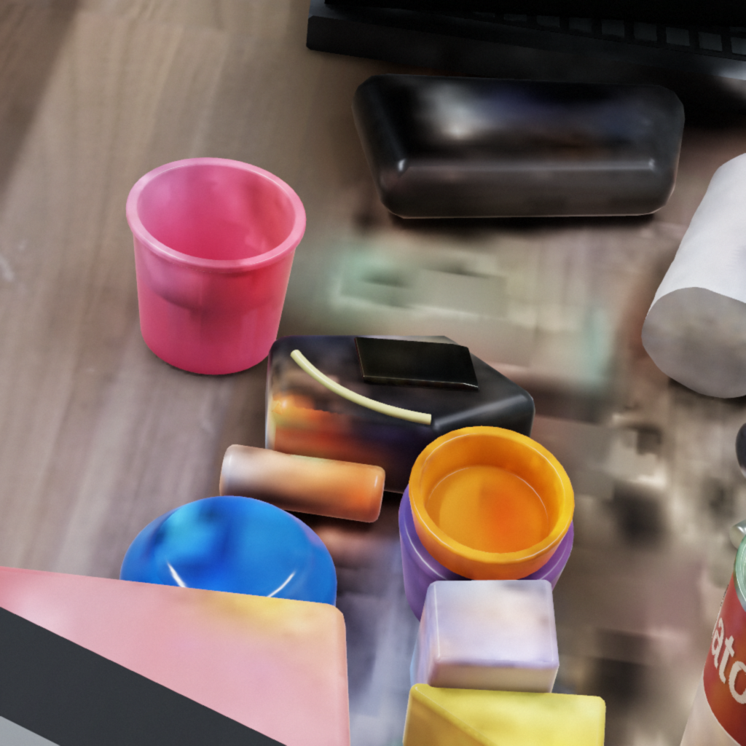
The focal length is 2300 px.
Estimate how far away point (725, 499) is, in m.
0.831
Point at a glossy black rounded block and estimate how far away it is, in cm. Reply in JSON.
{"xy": [527, 127], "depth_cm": 93.7}
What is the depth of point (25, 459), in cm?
81.6
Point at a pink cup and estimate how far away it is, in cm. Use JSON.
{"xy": [220, 321], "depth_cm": 83.7}
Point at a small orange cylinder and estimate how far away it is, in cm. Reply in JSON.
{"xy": [287, 489], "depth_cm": 79.4}
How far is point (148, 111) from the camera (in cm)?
97.7
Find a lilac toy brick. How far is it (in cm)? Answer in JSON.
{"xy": [495, 650], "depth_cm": 70.9}
